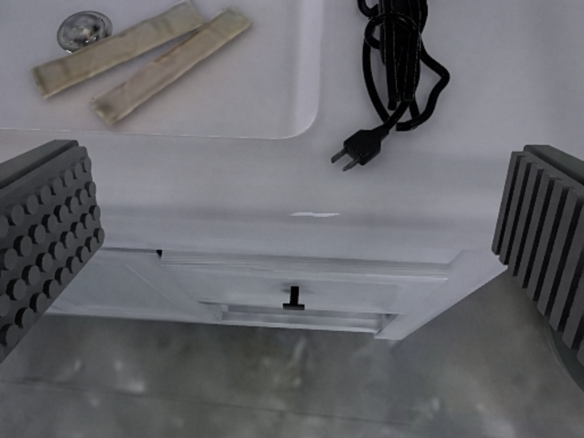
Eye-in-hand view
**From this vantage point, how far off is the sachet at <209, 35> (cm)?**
54

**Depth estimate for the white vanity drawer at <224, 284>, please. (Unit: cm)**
56

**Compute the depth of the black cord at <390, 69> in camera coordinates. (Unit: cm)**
32

